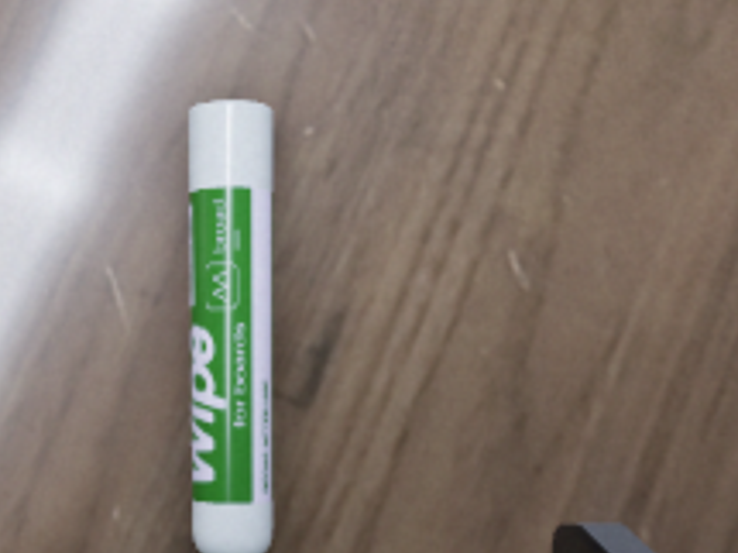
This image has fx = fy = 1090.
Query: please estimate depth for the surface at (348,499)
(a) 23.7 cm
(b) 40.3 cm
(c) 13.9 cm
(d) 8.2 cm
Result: a
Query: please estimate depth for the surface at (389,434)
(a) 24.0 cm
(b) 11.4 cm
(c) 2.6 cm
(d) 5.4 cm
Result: a
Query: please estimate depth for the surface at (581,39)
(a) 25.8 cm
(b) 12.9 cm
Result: a
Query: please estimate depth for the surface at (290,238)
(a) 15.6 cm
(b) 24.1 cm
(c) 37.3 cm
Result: b
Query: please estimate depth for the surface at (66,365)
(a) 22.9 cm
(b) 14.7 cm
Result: a
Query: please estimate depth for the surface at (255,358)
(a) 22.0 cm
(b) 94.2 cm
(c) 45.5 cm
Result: a
